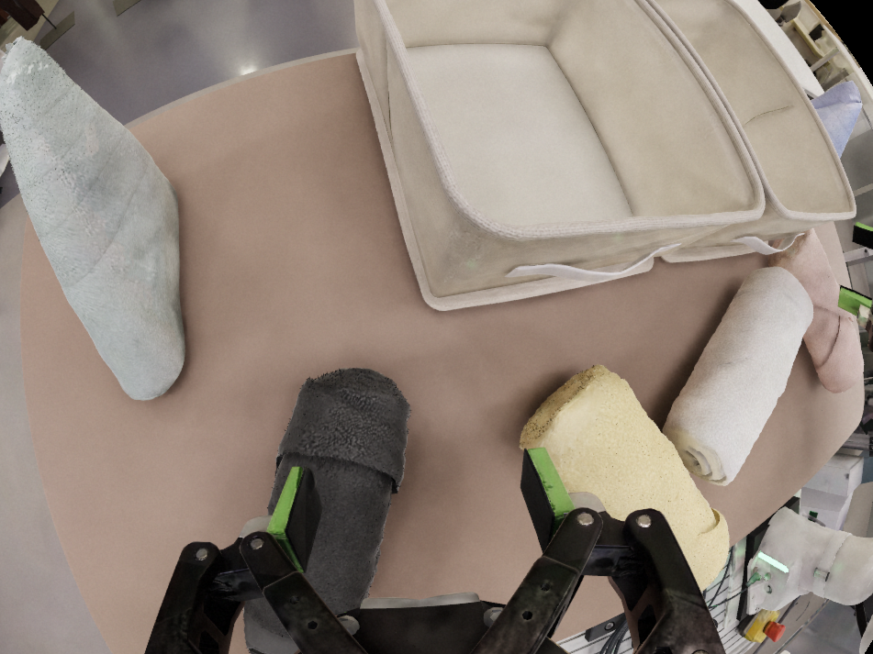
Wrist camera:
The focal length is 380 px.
> Compute the depth of the light blue gray towel @ [83, 199] in camera coordinates.
1: 28.0 cm
2: 14.9 cm
3: 98.4 cm
4: 52.5 cm
2
> From the camera, how far is the beige fabric bin @ [540, 103]?
1: 27.7 cm
2: 55.1 cm
1
> How far past the fingertips, in the pointing direction, is the white rolled towel @ [711, 399]?
1: 43.6 cm
2: 11.7 cm
3: 6.1 cm
4: 22.6 cm
3
> Which way, and how far, should the hand shift sideways to be centered on the white rolled towel @ [711, 399]?
1: right: 22.3 cm
2: left: 22.3 cm
1
> in my own camera frame should I move up or down so I'm pointing straight at the beige fabric bin @ [540, 103]
1: up
2: down
1
> Vertically, in the gripper's view, how far is the light blue gray towel @ [83, 199] from the jaws' center line?
1: up: 12.9 cm
2: down: 12.9 cm
1
> From the camera, how far is the surface at [584, 405]?
1: 42.8 cm
2: 93.5 cm
3: 19.6 cm
4: 204.4 cm
3
> Determine how far the end effector tips are from the surface at [83, 96].
1: 50.9 cm
2: 29.0 cm
2
